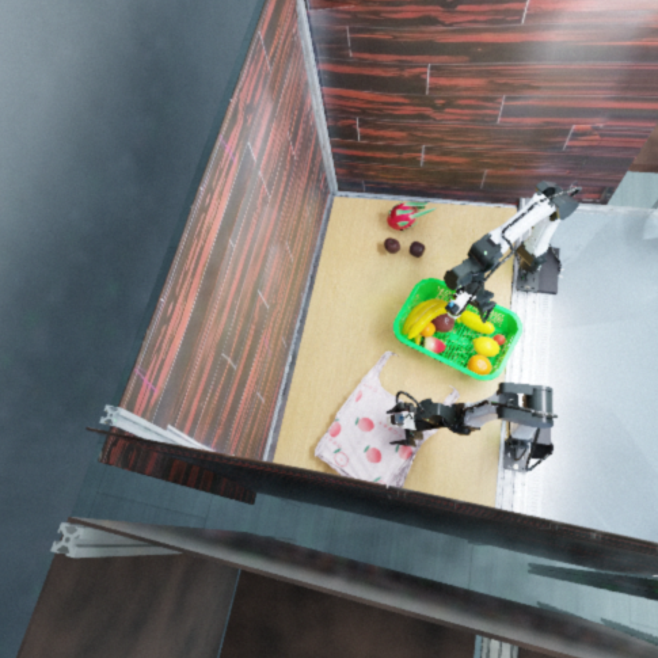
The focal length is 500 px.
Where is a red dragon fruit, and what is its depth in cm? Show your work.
Position in the image: (402, 216)
Opposite edges: (390, 226), (422, 202)
Size in pixels = √((422 - 390)² + (226 - 202)²) = 40 px
Physical size ≈ 14.6 cm
Distance from the camera = focal length · physical size / size in pixels = 500 · 14.6 / 40 = 182.5 cm
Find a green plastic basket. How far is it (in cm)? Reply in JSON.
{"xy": [512, 320], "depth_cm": 163.9}
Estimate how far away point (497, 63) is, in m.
1.41
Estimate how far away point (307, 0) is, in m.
1.39
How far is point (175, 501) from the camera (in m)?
2.44
